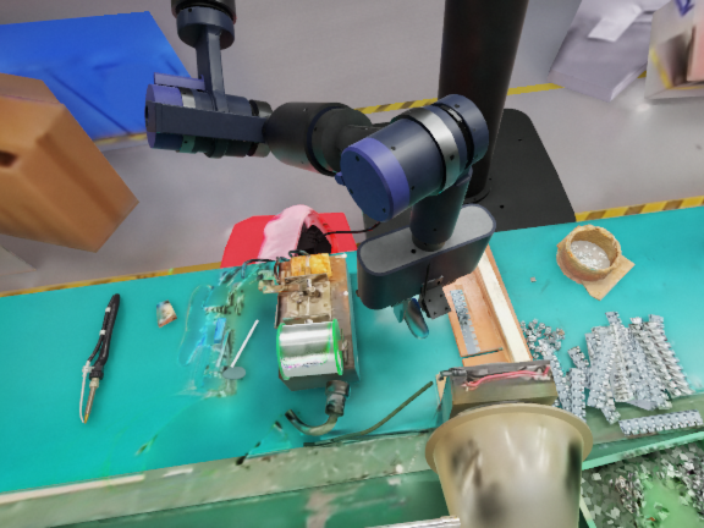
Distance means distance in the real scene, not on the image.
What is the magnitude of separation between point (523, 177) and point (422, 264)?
36.34 inches

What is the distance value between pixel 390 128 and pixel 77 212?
1.523m

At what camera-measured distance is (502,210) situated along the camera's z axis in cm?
117.5

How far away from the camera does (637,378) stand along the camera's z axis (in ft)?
1.858

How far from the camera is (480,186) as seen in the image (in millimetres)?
1177

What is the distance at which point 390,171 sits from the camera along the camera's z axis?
28.6 cm

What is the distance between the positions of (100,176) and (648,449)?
67.28 inches

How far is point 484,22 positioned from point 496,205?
51.8 centimetres

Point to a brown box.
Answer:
(18, 176)

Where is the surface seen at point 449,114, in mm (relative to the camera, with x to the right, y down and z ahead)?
(73, -111, 317)

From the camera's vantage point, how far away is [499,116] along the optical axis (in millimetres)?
990

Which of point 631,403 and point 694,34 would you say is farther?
point 694,34

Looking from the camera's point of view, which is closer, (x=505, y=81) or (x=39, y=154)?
(x=505, y=81)

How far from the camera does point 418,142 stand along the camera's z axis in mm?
297

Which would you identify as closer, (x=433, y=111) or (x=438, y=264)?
(x=433, y=111)

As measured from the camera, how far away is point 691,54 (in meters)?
1.649

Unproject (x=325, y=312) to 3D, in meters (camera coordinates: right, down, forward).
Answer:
(-0.034, 0.067, 0.608)

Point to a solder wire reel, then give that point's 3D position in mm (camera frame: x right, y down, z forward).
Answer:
(319, 342), at (-36, 92, 512)

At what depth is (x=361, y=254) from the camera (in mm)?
450
